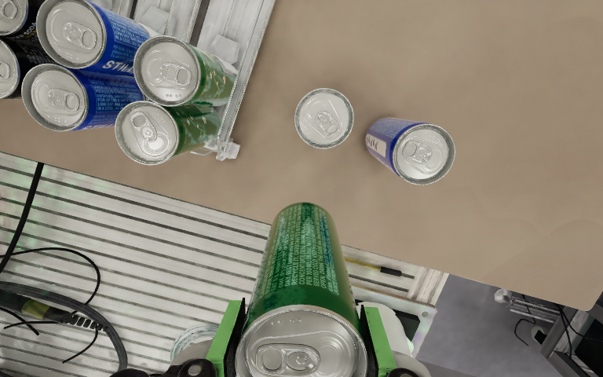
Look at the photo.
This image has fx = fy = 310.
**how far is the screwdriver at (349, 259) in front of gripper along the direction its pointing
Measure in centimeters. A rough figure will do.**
Around 39 centimeters to go.

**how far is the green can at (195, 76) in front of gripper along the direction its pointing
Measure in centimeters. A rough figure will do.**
Around 13 centimeters to go.

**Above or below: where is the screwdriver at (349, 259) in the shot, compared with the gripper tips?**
In the shot, the screwdriver at (349, 259) is above the gripper tips.

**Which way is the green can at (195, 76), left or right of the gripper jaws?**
Left, that's it.

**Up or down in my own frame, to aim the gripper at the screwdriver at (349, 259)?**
It's down.

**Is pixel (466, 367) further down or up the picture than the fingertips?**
Pixel (466, 367) is further down in the picture.

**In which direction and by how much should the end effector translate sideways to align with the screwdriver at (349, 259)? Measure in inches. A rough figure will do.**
Probably 3 inches to the right.

